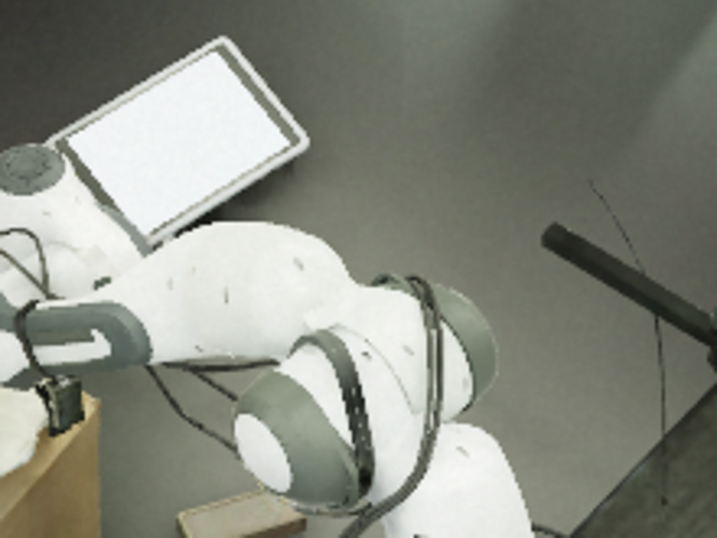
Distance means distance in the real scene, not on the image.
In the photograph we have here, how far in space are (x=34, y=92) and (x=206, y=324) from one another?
1.201m

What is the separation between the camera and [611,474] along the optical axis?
2.973m

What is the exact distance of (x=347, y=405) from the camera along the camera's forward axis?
6.595 ft

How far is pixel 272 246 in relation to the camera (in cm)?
207.8

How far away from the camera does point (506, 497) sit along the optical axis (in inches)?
79.68

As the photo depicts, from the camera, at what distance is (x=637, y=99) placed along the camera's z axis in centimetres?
332.1

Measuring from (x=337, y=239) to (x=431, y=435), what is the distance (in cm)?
115.8

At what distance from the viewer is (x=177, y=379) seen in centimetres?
301.3

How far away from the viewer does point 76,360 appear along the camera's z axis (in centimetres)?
223.5

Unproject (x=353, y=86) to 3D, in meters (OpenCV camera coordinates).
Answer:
(-0.006, -0.222, 3.302)

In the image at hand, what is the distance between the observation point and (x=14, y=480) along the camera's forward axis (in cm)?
260.3

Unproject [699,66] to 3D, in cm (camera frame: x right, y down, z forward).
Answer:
(42.2, -25.0, 336.1)

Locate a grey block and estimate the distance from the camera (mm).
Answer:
(239, 533), 2859 mm

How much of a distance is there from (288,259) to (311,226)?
109.3 cm

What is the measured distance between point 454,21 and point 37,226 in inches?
44.57
